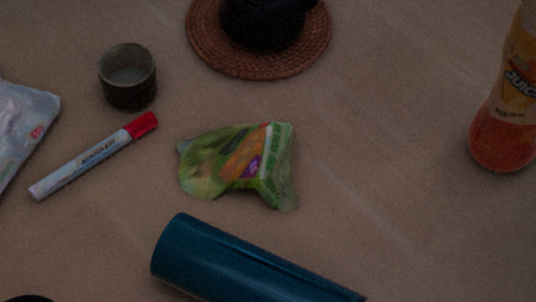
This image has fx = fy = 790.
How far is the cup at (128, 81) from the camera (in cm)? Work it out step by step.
True span ≈ 6.8 cm
Edge pixels: (122, 43), (133, 109)
Span in the image = √((133 - 122)² + (109 - 43)²) = 67 px
Depth = focal length · true span / span in the image = 790 · 6.8 / 67 = 80.2 cm
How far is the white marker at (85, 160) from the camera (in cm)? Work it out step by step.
True span ≈ 11.1 cm
Edge pixels: (31, 195), (128, 133)
Span in the image = √((128 - 31)² + (195 - 133)²) = 115 px
Depth = focal length · true span / span in the image = 790 · 11.1 / 115 = 76.3 cm
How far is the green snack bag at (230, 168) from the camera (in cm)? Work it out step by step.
True span ≈ 11.0 cm
Edge pixels: (178, 172), (292, 165)
Span in the image = √((292 - 178)² + (172 - 165)²) = 114 px
Depth = focal length · true span / span in the image = 790 · 11.0 / 114 = 76.2 cm
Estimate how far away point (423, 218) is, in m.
0.741
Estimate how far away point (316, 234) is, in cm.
73.2
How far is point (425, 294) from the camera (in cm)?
70.0
